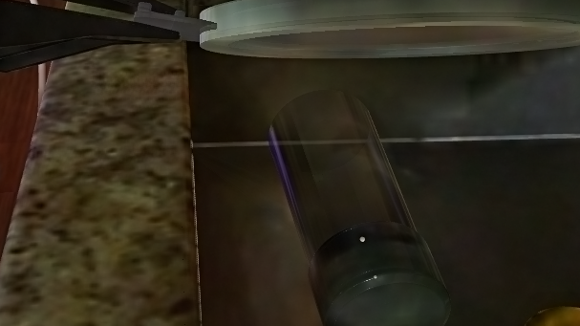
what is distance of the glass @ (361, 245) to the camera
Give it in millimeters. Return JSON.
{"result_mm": 496}
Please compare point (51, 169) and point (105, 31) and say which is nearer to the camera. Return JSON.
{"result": "point (105, 31)"}
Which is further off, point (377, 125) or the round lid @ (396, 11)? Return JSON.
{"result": "point (377, 125)"}
